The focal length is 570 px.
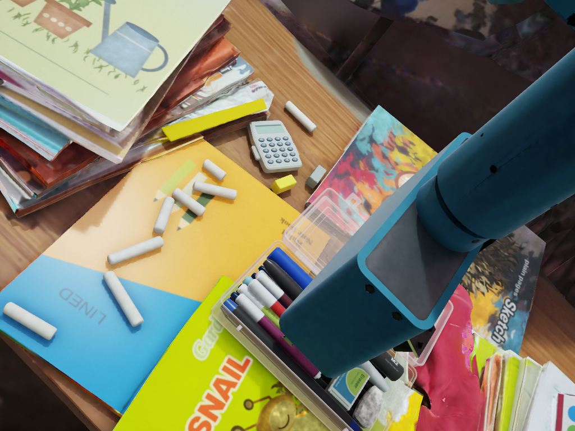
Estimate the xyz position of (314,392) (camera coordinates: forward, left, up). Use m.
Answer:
(0.418, -0.020, -0.130)

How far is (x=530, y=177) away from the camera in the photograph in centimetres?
23.3

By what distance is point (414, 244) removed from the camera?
0.28 metres

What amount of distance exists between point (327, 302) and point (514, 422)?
27.9cm

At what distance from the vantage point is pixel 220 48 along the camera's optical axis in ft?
1.83

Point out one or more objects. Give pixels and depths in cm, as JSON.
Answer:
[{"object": "white stick", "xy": [198, 187], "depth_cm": 49.0}, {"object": "smudged whitish eraser", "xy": [370, 398], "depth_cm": 43.8}, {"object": "red felt pen", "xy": [267, 297], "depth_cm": 42.9}]

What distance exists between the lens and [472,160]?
0.829 feet

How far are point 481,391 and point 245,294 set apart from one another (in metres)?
0.23

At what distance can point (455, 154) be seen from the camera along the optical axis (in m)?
0.27

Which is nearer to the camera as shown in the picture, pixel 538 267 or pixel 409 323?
pixel 409 323

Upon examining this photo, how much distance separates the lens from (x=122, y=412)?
14.98 inches

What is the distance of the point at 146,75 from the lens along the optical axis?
1.398ft

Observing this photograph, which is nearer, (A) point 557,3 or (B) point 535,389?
(A) point 557,3

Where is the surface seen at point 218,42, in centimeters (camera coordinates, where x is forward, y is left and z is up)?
(56.1, 6.8, 17.1)

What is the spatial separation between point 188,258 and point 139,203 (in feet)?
0.20

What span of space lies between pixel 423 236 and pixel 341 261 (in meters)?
0.04

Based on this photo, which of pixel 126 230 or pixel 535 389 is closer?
pixel 126 230

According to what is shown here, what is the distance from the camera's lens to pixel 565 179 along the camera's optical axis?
22.9cm
